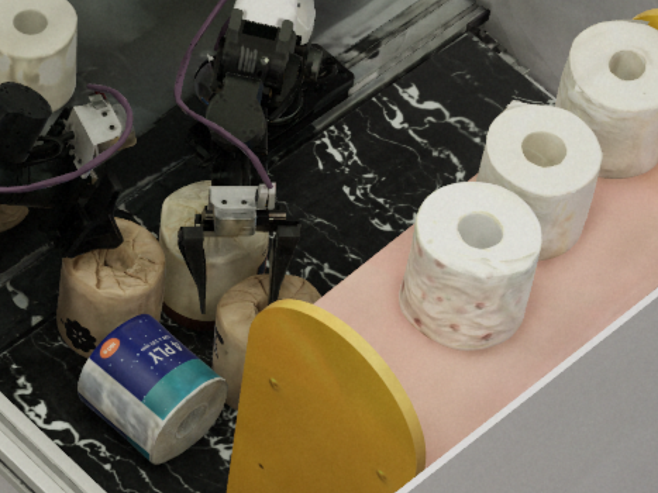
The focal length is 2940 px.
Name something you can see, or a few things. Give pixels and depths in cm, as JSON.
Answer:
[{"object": "paper roll", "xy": [145, 399], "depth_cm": 293.9}, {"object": "white roll", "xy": [458, 235], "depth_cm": 257.1}]

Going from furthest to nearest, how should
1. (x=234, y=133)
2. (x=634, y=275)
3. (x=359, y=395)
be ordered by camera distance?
(x=234, y=133) > (x=634, y=275) > (x=359, y=395)

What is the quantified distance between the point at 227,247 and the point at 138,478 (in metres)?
0.254

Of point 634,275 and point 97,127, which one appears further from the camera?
point 97,127

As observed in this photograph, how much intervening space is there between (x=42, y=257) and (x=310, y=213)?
0.979 feet

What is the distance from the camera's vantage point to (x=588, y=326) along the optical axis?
2.652 m

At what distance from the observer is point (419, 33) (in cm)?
340.4

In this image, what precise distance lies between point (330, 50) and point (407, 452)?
97.2 cm

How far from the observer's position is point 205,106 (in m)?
3.297

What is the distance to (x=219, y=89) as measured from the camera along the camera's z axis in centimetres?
295.7

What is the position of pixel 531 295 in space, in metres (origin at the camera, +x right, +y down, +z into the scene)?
(0.184, 0.044, 2.667)

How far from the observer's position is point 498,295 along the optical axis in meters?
2.564

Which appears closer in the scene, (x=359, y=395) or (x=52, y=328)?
(x=359, y=395)

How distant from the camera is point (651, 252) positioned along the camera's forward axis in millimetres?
2711

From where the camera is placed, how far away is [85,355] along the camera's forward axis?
306.8cm

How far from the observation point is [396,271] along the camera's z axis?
266.9 cm

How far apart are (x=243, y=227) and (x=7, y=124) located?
248 millimetres

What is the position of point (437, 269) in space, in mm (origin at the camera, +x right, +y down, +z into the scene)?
(94, 20, 2557)
